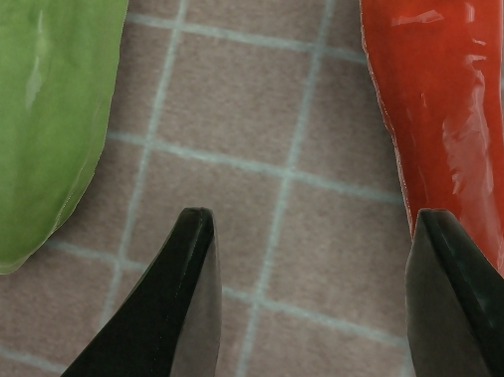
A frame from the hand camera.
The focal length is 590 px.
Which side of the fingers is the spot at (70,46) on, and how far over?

65 millimeters to the left

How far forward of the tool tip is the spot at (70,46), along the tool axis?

approximately 70 millimeters

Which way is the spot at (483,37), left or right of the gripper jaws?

right

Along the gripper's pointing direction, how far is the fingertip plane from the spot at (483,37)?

approximately 49 millimeters

